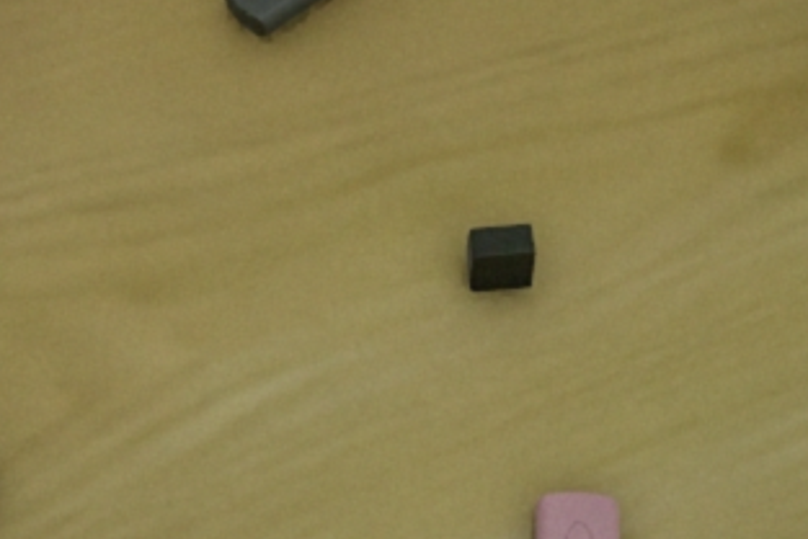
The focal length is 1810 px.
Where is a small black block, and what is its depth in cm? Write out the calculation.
Position in the image: (496, 259)
Edge pixels: (467, 257), (533, 257)
Apparent size = 533 - 467 = 66 px
Actual size ~ 1.7 cm
Depth = focal length * actual size / apparent size = 1810 * 1.7 / 66 = 46.6 cm
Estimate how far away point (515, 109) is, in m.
0.505
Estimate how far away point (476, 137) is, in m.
0.500
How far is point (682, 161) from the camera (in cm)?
49.9
